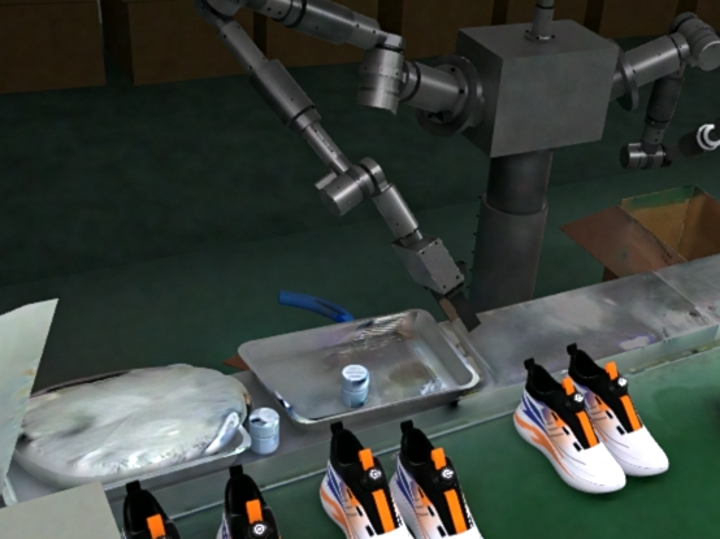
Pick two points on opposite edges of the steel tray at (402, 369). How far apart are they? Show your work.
Actual size ~ 37.1 cm
Edge pixels: (266, 389), (459, 351)
Apparent size = sqrt((459 - 266)**2 + (389 - 351)**2) = 197 px
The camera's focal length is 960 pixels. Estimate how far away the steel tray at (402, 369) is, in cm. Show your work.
Depth = focal length * actual size / apparent size = 960 * 37.1 / 197 = 180.8 cm
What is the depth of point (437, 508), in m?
1.477
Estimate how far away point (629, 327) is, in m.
2.036
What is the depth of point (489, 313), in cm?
201.9
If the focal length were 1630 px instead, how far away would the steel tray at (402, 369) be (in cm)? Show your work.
Depth = focal length * actual size / apparent size = 1630 * 37.1 / 197 = 307.0 cm
